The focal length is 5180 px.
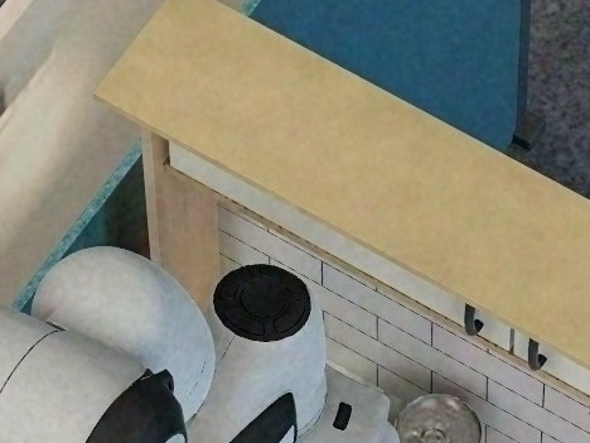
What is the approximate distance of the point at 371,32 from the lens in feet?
14.311

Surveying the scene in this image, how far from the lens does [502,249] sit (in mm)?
3607

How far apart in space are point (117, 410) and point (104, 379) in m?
0.028

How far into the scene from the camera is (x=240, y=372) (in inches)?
142.61

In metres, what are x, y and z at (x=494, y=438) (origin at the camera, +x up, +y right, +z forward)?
(-0.167, 0.154, 3.997)

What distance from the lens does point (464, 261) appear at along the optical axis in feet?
11.820

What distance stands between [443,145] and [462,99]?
1044 mm

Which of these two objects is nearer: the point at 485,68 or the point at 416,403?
the point at 416,403

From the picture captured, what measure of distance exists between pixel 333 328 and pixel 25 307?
0.809ft

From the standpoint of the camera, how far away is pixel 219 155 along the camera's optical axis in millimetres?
3650

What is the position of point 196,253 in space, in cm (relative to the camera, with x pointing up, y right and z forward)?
(-2.4, -7.6, 397.5)

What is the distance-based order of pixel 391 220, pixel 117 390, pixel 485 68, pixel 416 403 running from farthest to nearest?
pixel 485 68, pixel 416 403, pixel 391 220, pixel 117 390

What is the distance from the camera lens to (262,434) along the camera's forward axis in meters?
3.633

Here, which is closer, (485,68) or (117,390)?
(117,390)

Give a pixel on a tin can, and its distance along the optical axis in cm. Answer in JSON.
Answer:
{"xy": [422, 429], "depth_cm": 393.5}

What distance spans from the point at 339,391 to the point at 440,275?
197 millimetres

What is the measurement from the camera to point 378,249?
11.841ft

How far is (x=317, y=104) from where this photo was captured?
3.671m
